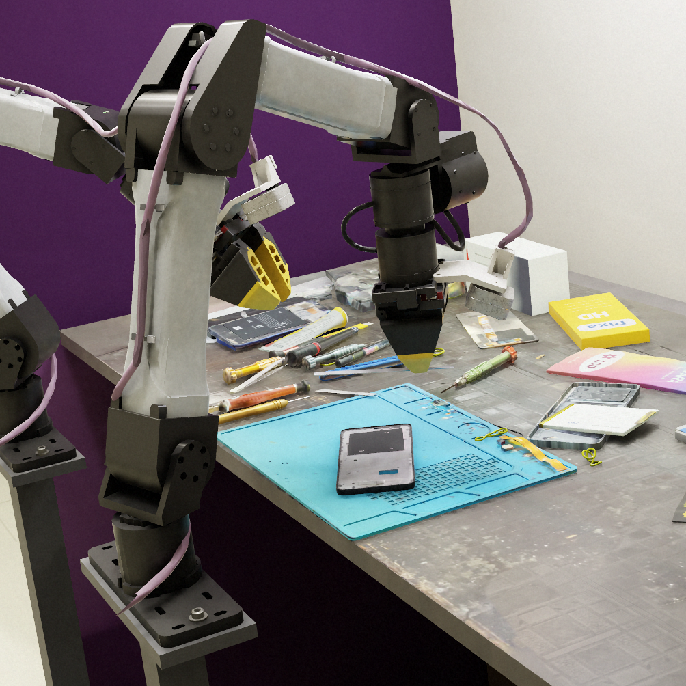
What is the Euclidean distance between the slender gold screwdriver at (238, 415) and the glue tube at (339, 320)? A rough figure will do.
Straight line: 0.3 metres.
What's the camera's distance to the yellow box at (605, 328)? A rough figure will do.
Maybe 1.7 metres.
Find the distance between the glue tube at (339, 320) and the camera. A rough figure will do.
Roughly 1.8 metres.
